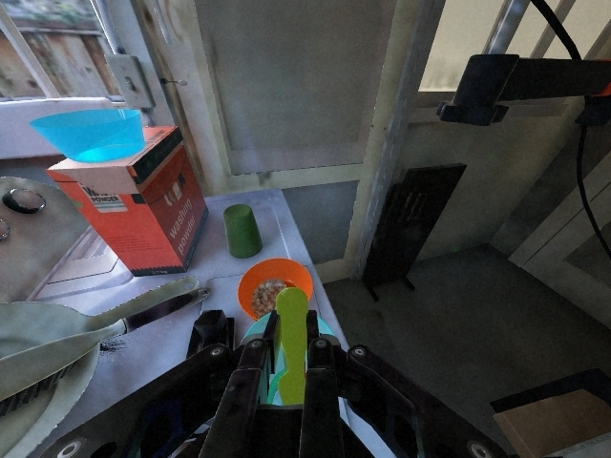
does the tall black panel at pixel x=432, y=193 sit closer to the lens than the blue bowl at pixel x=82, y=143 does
Nope.
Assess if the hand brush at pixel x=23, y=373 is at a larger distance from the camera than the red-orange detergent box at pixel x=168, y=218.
Nope.
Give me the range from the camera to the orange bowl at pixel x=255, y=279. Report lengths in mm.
363
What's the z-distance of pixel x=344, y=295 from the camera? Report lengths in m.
1.402
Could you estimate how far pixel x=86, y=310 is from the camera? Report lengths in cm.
34.4
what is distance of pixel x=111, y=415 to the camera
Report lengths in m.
0.067
